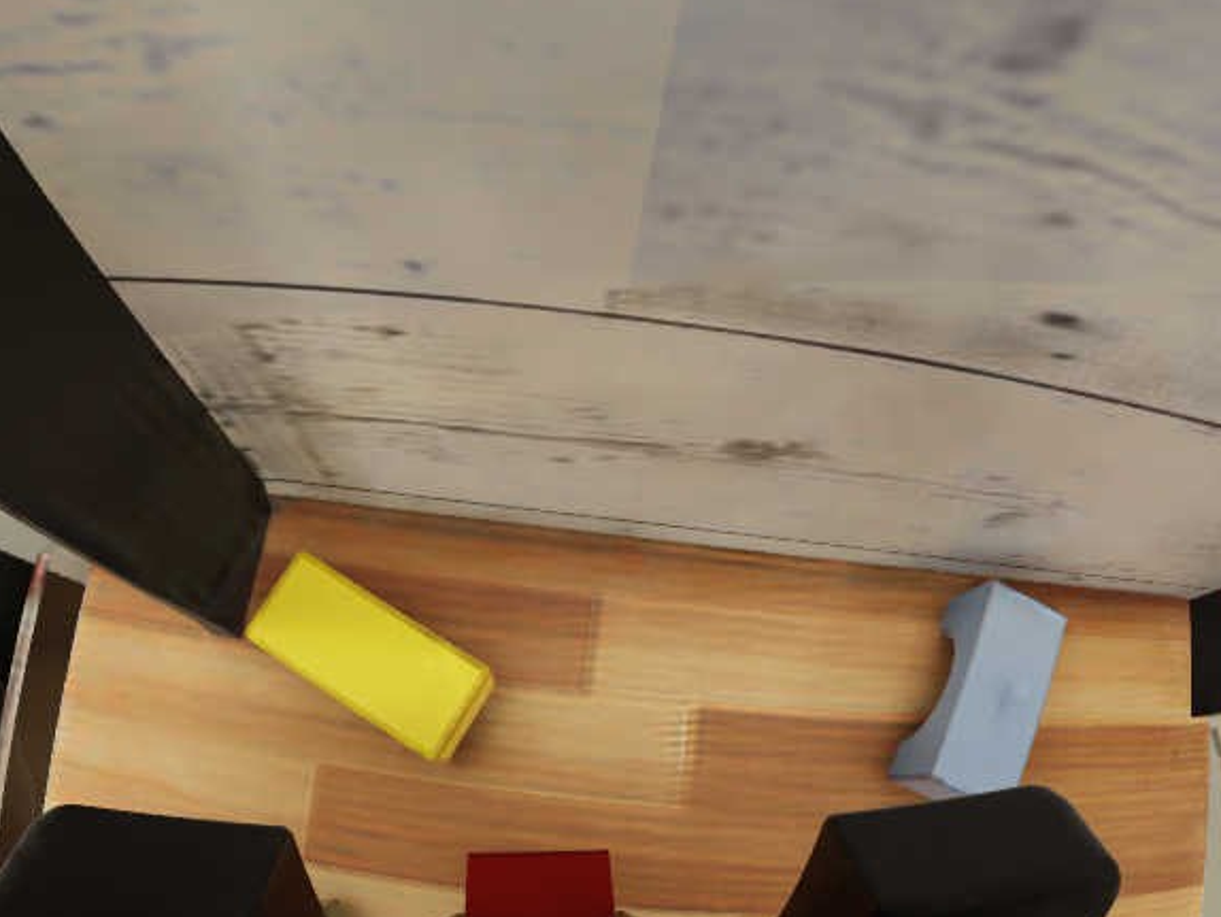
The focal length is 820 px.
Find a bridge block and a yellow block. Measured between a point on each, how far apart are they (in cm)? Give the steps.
Bridge block: at (1013, 649), depth: about 20.4 cm
Yellow block: at (407, 703), depth: about 19.7 cm
Difference across the image: about 16.7 cm
Depth difference = 20.4 - 19.7 = 0.7 cm
Total distance = sqrt(difference across the image^2 + depth difference^2) = sqrt(16.7^2 + 0.7^2) = 16.7 cm
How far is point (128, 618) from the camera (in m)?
0.232
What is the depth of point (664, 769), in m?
0.221
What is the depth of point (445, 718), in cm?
19.6
